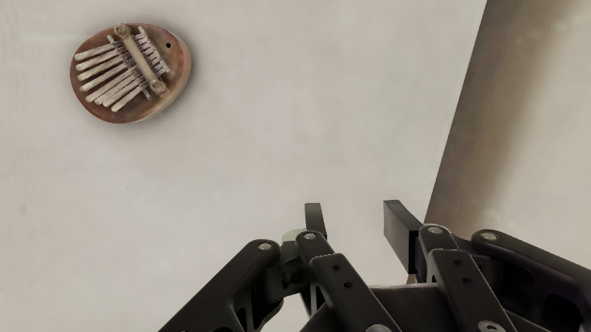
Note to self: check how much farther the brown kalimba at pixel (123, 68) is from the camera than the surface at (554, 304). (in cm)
Around 7.2 centimeters.
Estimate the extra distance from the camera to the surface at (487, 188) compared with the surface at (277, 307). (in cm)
Around 13.6 centimeters.
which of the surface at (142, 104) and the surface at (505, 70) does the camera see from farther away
The surface at (505, 70).
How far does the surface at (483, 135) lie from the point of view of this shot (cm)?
Around 27.2 centimeters.
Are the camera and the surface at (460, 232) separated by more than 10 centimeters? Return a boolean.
True
